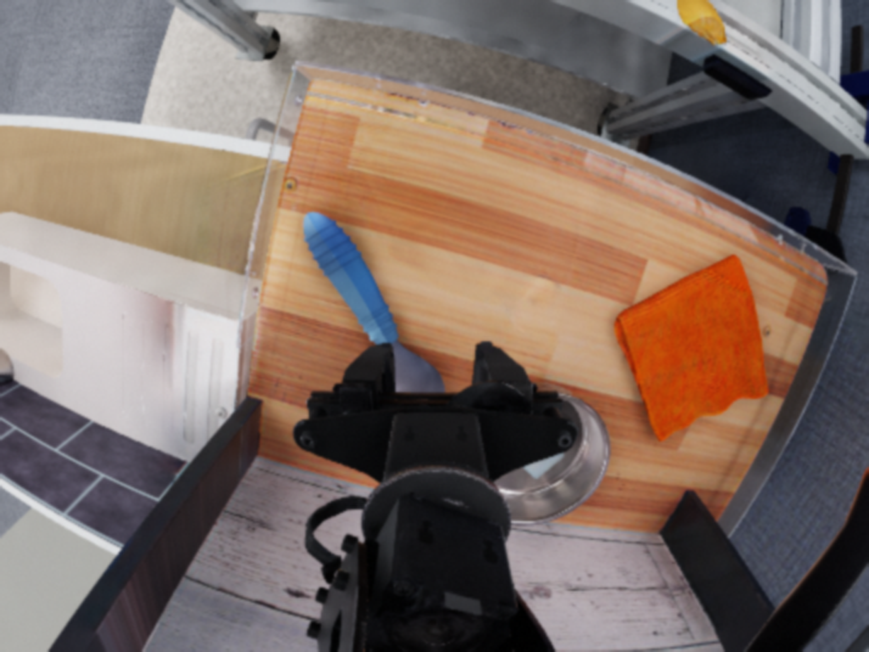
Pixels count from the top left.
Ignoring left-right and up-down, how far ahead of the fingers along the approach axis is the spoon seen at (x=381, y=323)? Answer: 42 mm
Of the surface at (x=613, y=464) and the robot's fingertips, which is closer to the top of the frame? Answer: the robot's fingertips
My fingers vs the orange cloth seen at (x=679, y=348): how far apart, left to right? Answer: right 160 mm
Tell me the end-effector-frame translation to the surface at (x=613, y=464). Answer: right 129 mm, then down 100 mm, then forward 50 mm
